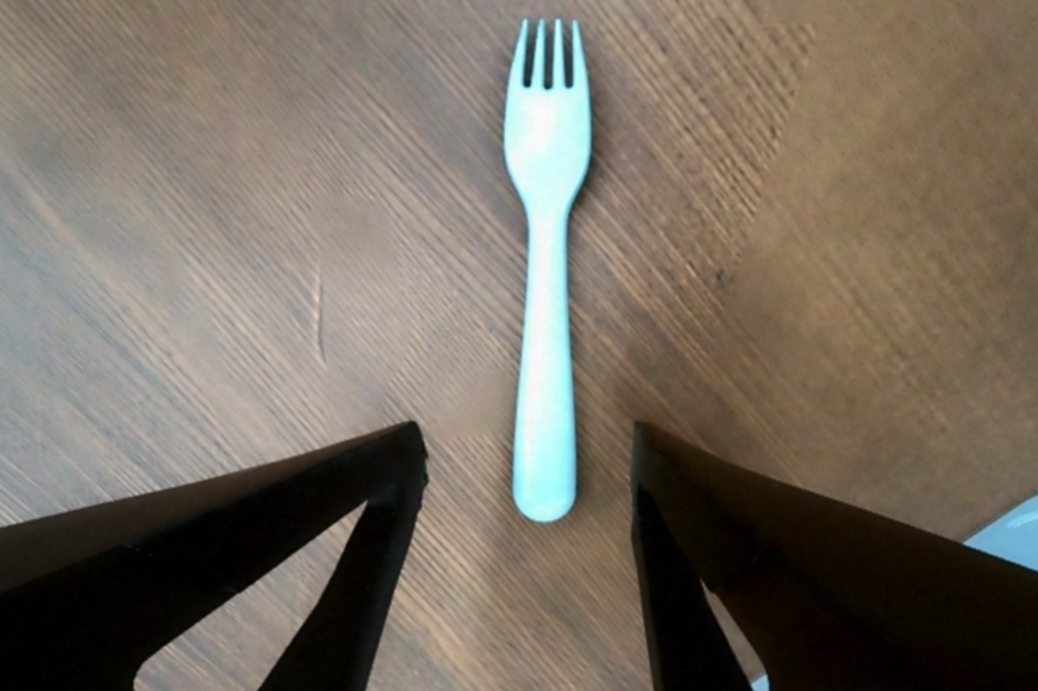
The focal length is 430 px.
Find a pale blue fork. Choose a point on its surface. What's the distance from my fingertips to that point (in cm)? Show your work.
Where the fingertips would meet: pixel (526, 447), depth: about 9.4 cm
Pale blue fork: pixel (535, 163), depth: about 12.6 cm
Ahead = object depth - fingertip depth = 12.6 - 9.4 = 3.2 cm
Right of the fingertips: about 0.0 cm
Down from the fingertips: about -7.8 cm
Straight-line distance = sqrt(ahead^2 + right^2 + down^2) = sqrt(3.2^2 + 0.0^2 + (-7.8)^2) = 8.4 cm
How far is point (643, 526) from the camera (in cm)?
8.0
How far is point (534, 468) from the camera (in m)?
0.144
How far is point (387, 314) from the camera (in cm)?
14.4
